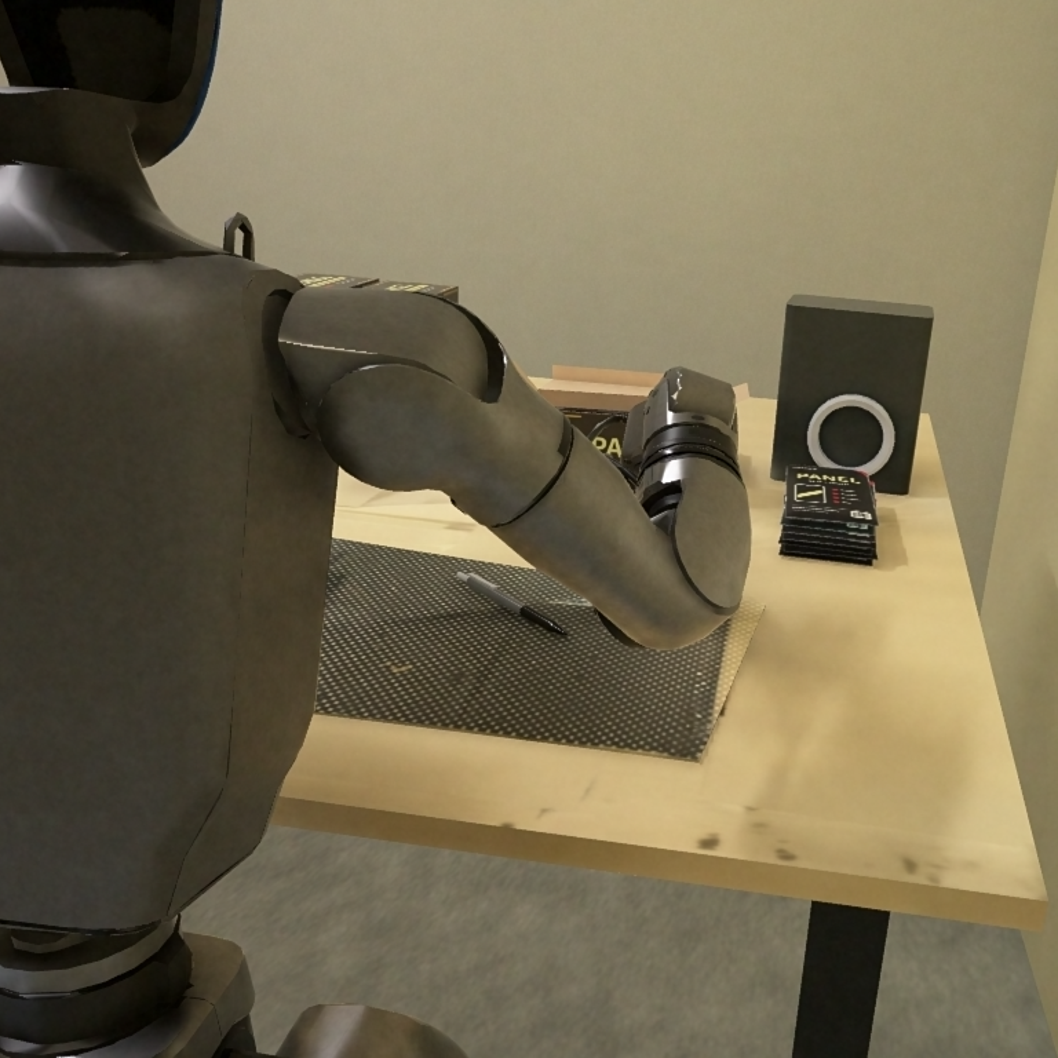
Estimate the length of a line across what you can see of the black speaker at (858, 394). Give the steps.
Physical span: about 15.7 cm
Edges: (778, 387), (921, 401)
Span in the image = sqrt((921 - 778)^2 + (401 - 387)^2) = 144 px
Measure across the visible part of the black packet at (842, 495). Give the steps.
Physical span: about 8.8 cm
Edges: (785, 490), (873, 498)
Span in the image = sqrt((873 - 785)^2 + (498 - 490)^2) = 88 px
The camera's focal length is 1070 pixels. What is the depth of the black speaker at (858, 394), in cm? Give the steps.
Distance from the camera = focal length * physical span / span in the image = 1070 * 15.7 / 144 = 116.7 cm
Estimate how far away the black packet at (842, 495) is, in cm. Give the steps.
Distance from the camera = focal length * physical span / span in the image = 1070 * 8.8 / 88 = 107.0 cm
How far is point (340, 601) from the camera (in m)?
0.846
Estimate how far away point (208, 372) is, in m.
0.420
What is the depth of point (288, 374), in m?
0.461
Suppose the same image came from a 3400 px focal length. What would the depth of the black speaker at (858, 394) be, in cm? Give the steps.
Distance from the camera = focal length * physical span / span in the image = 3400 * 15.7 / 144 = 370.7 cm
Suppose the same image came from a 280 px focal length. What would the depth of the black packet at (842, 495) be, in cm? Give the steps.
Distance from the camera = focal length * physical span / span in the image = 280 * 8.8 / 88 = 28.0 cm
